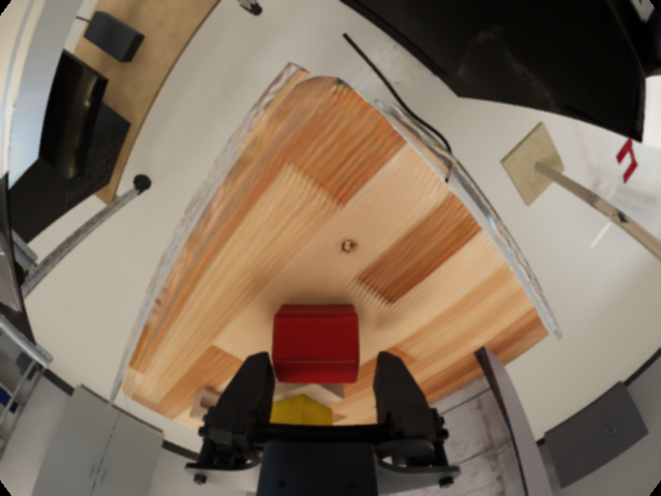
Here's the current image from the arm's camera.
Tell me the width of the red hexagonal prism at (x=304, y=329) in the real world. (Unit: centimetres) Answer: about 4.0 cm
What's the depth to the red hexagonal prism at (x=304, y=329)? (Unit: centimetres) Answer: about 12.5 cm
